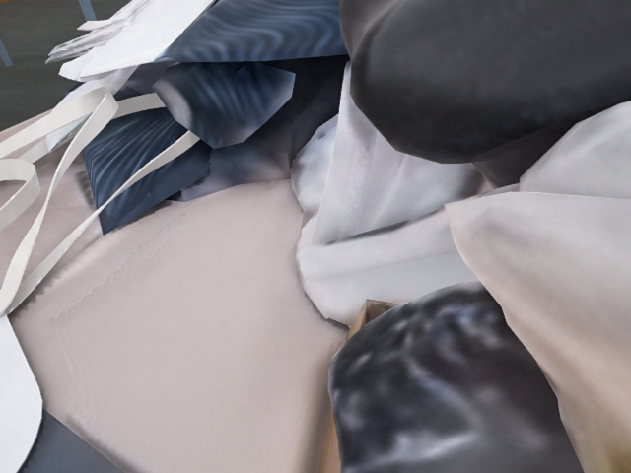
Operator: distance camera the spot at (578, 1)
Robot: about 14 cm
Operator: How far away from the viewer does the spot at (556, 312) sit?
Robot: about 12 cm
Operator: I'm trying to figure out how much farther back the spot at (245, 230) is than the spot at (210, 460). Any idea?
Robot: about 14 cm
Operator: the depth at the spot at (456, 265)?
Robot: about 26 cm
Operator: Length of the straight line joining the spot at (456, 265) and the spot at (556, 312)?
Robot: about 14 cm
